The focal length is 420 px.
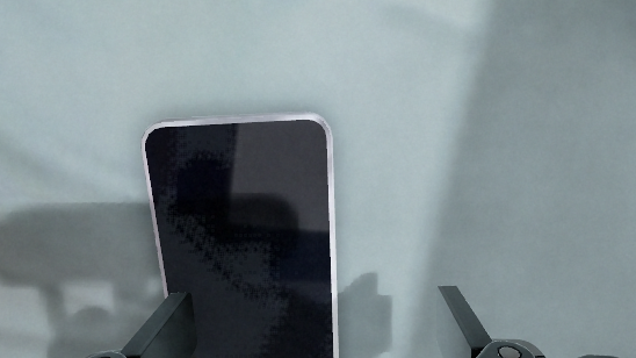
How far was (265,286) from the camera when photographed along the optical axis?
7.58 inches

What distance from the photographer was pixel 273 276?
0.191 meters

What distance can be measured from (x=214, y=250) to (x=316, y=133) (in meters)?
0.069

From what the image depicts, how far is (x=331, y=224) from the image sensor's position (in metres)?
0.187

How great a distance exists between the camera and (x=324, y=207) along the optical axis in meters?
0.184

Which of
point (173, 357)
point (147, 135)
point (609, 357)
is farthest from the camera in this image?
point (147, 135)

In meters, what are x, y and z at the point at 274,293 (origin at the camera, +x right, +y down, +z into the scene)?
(-0.020, 0.053, 0.194)

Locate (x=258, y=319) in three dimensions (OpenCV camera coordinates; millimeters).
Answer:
(-28, 66, 197)

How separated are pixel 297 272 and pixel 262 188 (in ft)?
0.142

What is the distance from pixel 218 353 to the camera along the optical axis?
20.1 centimetres

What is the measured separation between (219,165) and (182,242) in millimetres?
39

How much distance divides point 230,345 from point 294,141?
4.10 inches

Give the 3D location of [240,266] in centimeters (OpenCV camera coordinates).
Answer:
(-3.5, 4.0, 18.9)

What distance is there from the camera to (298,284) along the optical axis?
0.193 metres

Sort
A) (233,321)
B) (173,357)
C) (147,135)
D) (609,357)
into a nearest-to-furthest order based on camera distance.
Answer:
(609,357) < (173,357) < (147,135) < (233,321)

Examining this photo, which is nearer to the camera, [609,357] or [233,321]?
[609,357]

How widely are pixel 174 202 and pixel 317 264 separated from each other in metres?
0.069

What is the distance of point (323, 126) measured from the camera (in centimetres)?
17.5

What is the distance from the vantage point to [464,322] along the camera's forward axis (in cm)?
11.6

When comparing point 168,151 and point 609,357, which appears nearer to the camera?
point 609,357

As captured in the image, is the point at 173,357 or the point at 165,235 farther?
the point at 165,235

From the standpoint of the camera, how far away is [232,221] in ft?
0.600
